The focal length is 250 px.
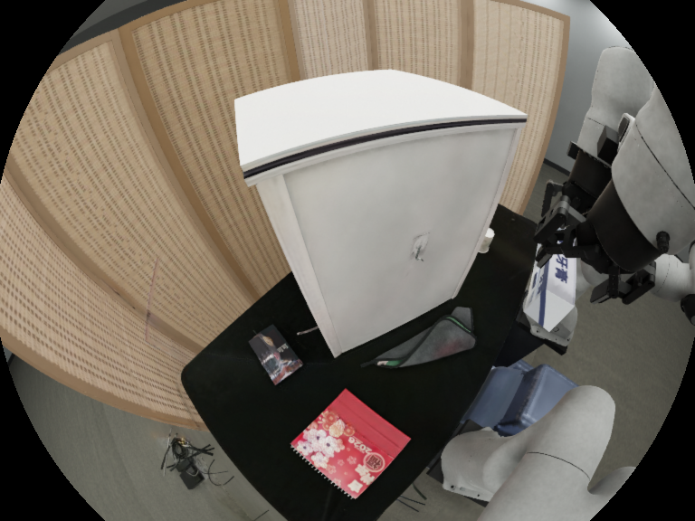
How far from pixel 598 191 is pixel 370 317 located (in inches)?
18.26

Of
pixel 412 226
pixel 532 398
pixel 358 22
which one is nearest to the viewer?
pixel 412 226

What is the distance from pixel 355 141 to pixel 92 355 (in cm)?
74.4

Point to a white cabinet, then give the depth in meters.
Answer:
[396, 217], 0.308 meters

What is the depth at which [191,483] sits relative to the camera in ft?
2.59

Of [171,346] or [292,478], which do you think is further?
[171,346]

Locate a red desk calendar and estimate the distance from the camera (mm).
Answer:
(351, 446), 464 mm

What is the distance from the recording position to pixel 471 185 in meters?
0.33

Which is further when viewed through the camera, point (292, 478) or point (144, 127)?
point (144, 127)

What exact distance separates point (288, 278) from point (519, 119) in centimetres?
76.1

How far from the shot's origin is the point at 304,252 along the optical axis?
279 mm

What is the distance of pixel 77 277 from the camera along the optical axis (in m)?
0.40

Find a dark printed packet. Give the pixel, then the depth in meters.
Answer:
[283, 355], 0.635 meters

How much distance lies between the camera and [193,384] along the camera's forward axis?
1.896 feet

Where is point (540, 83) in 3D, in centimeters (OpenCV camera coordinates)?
(91.8, -84.1, 68.3)

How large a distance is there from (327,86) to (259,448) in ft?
2.69

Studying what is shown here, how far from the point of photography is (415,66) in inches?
36.53

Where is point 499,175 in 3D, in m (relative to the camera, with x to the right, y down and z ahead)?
(0.252, -0.142, 0.337)

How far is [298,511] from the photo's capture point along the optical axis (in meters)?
0.36

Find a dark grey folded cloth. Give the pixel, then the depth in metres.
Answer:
(420, 351), 0.589 metres

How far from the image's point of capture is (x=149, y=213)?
678 mm
